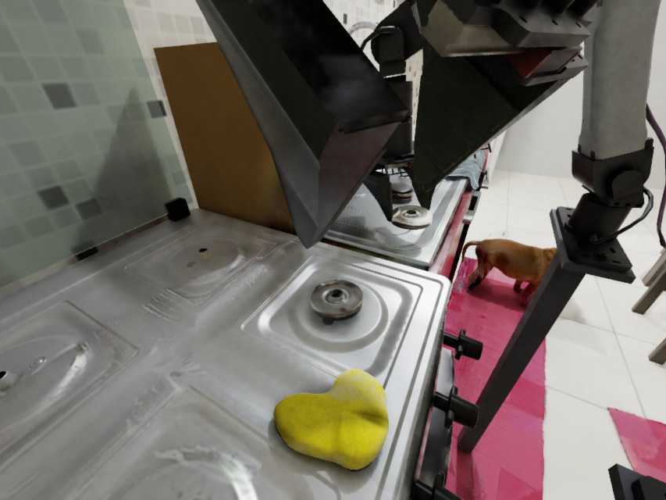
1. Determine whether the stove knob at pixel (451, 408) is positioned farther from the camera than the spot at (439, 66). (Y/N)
Y
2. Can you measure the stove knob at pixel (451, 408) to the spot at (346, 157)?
30.7 cm
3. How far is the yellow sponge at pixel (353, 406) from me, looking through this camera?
23.8 cm
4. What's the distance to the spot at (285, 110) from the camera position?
6.1 cm
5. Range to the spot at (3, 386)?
26.8 cm
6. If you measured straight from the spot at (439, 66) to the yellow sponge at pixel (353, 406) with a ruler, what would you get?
25.3 cm
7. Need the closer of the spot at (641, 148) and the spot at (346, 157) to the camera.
the spot at (346, 157)
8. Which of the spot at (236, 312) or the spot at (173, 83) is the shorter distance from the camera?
the spot at (236, 312)
